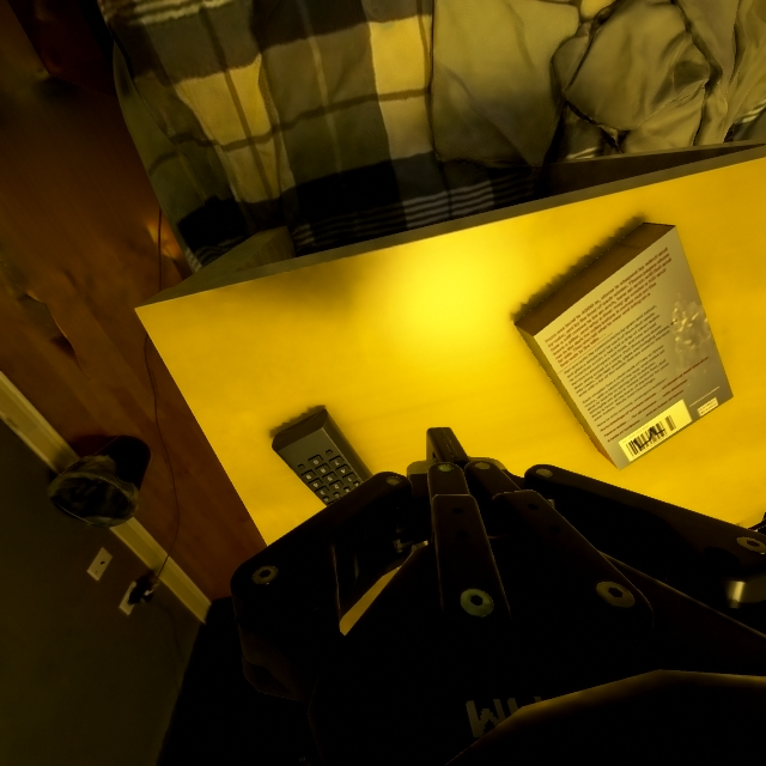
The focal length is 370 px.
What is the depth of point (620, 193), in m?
0.242
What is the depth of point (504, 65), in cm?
51.5
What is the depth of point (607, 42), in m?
0.486
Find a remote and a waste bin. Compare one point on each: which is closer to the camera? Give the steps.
Remote: at (321, 444), depth ~ 28.1 cm
Waste bin: at (85, 486), depth ~ 138.2 cm
Comparison: 28.1 < 138.2
Closer to the camera: remote
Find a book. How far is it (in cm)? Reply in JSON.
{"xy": [584, 339], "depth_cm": 25.8}
